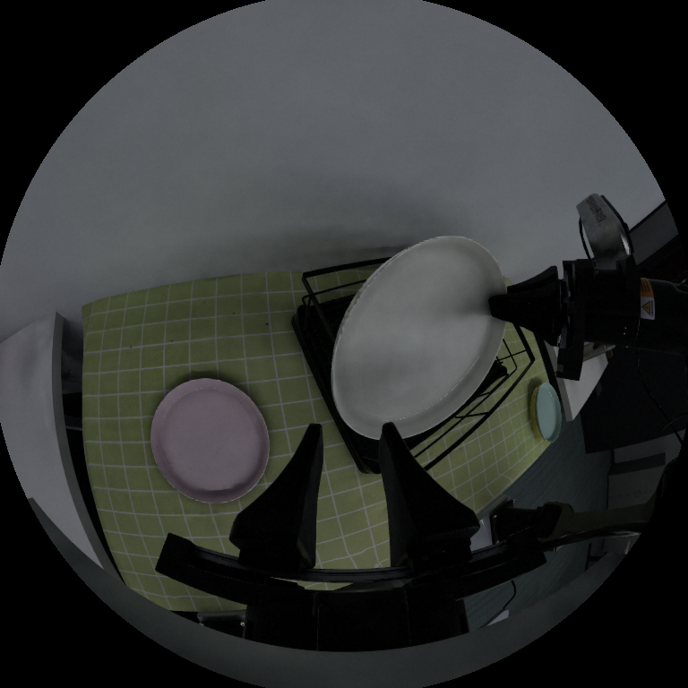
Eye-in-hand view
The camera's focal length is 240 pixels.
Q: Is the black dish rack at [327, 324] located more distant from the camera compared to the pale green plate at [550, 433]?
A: No.
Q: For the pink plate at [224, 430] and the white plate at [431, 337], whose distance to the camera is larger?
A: The pink plate.
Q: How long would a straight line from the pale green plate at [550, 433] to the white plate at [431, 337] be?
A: 696 mm.
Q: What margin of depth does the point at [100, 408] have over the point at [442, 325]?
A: 52 mm.
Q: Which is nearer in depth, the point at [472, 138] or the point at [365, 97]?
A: The point at [365, 97].
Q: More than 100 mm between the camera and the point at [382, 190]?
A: Yes.
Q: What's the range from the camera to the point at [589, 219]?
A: 77 mm.
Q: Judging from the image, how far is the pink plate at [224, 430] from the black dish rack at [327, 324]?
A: 218 mm.
